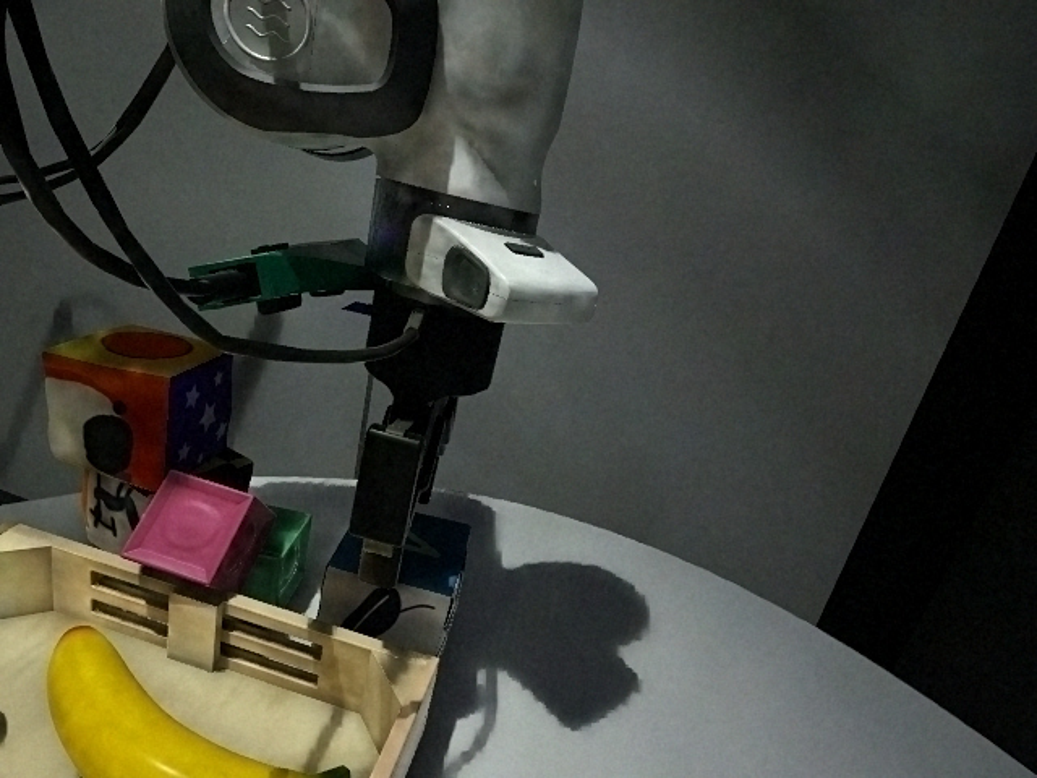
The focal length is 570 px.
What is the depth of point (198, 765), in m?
0.259
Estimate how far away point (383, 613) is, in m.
0.347
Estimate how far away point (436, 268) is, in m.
0.267
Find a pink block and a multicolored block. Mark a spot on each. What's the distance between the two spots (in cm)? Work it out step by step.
Pink block: pixel (217, 521), depth ≈ 33.4 cm
Multicolored block: pixel (174, 401), depth ≈ 35.4 cm
Gap in the image plane ≈ 7.9 cm
Depth gap = 35.4 - 33.4 = 2.0 cm
Distance = √(gap in the image plane² + depth gap²) = √(7.9² + 2.0²) = 8.1 cm
